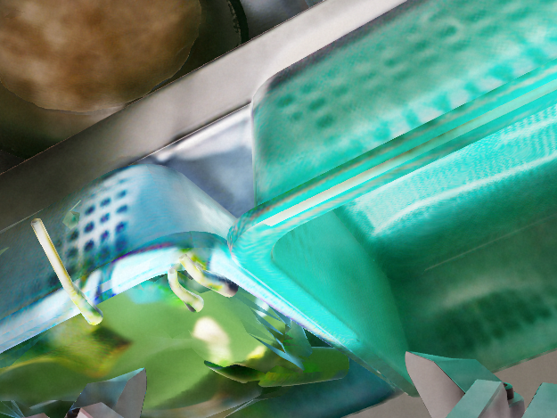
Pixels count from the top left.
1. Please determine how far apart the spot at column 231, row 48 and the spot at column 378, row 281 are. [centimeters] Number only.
27.6
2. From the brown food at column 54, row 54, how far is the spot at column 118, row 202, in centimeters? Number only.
33.0
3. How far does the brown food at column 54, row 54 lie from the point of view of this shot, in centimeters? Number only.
59.1
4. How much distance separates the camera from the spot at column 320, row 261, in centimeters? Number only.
36.9
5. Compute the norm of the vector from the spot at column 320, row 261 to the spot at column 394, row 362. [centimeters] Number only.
13.8
